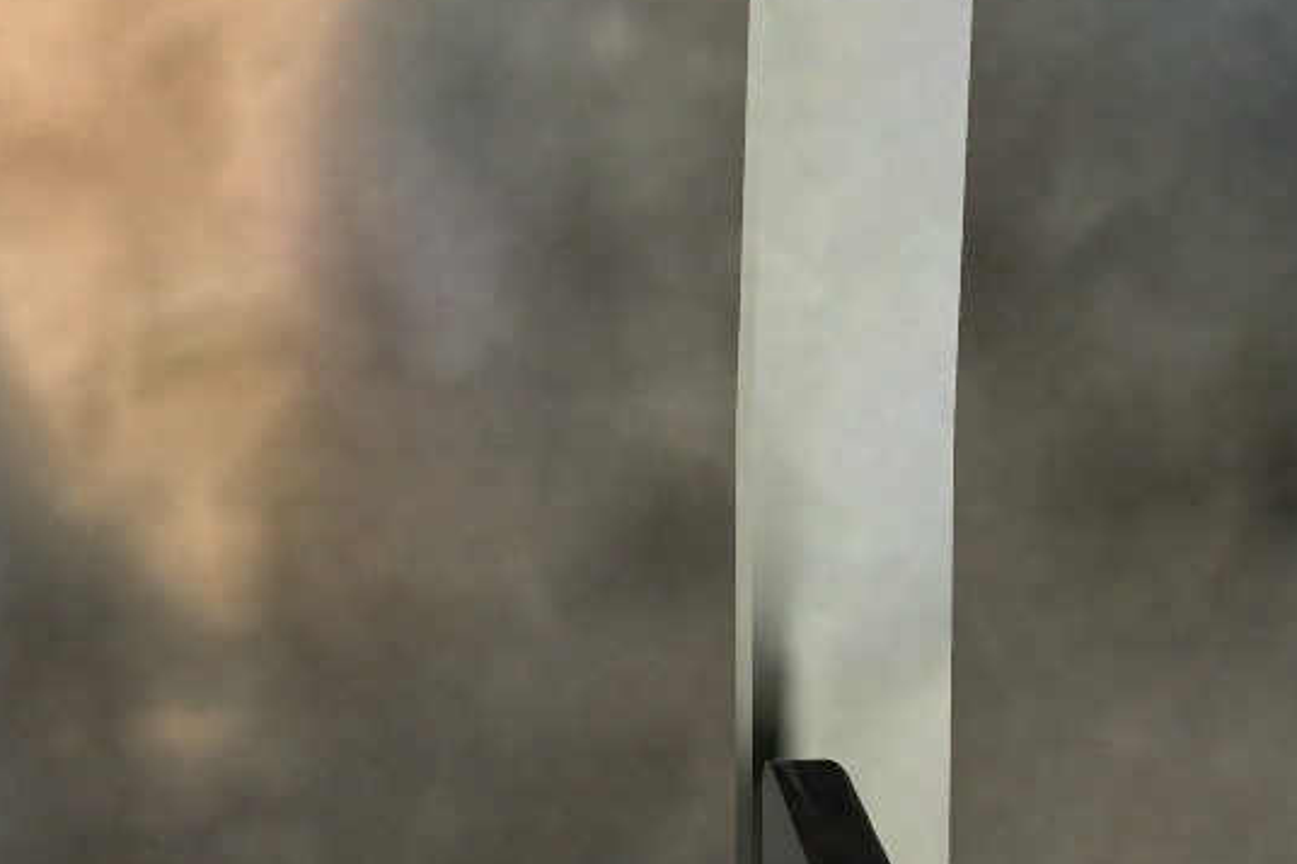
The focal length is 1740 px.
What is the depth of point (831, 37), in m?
0.219
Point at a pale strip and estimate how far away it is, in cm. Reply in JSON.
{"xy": [860, 73], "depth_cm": 22.0}
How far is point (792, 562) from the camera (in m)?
0.224
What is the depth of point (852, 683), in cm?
22.8
